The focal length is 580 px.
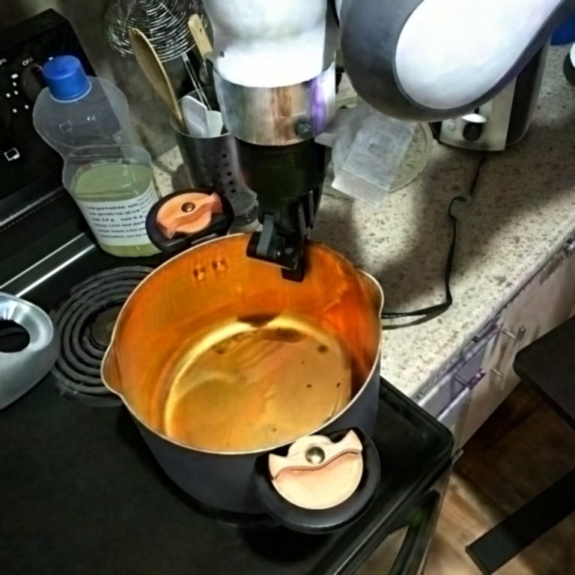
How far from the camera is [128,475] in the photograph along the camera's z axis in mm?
600

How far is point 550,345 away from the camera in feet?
2.522

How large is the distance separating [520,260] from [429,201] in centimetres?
16.3

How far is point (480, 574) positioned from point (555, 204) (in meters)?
0.871

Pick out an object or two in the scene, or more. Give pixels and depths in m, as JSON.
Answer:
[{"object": "bottle", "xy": [120, 211], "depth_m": 0.712}, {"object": "pot", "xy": [196, 361], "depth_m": 0.614}, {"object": "white spatula", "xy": [192, 118], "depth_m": 0.723}, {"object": "black power cord", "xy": [451, 259], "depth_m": 0.780}, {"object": "wire skimmer", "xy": [117, 7], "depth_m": 0.768}]

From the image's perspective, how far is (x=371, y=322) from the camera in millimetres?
511

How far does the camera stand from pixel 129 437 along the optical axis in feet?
2.055

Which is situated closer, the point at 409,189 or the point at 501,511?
the point at 409,189

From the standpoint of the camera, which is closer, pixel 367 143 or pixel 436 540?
pixel 367 143

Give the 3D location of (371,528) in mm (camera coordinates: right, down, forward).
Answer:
(78, 223, 533)

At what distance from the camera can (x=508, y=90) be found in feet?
2.725

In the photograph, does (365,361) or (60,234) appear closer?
(365,361)

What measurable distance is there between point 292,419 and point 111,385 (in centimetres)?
18.4

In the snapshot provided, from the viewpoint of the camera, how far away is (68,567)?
54.8cm

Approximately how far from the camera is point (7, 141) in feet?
2.247

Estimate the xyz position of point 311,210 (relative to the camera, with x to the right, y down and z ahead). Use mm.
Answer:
(22, -69, 522)

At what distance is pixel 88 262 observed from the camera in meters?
0.800

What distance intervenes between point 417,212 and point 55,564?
63.8cm
